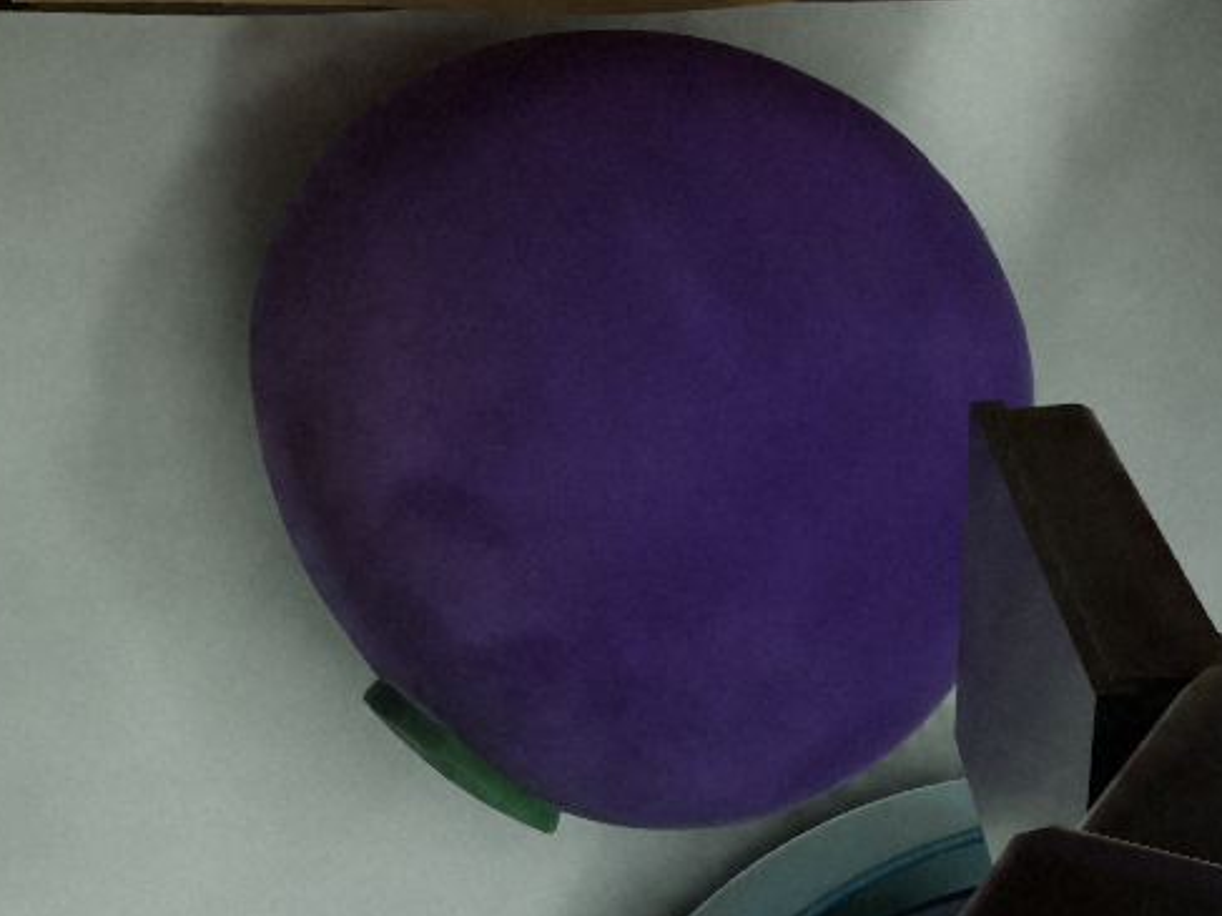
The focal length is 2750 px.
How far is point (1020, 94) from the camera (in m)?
0.304
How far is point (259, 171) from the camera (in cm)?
29.3
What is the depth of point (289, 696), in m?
0.297
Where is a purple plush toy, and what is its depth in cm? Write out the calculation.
Location: (769, 314)
Edges: (482, 48), (825, 792)
Size in the image = √((825 - 482)² + (792 - 48)²) = 819 px
Real size ≈ 7.6 cm
Depth = focal length × real size / size in the image = 2750 × 7.6 / 819 = 25.5 cm
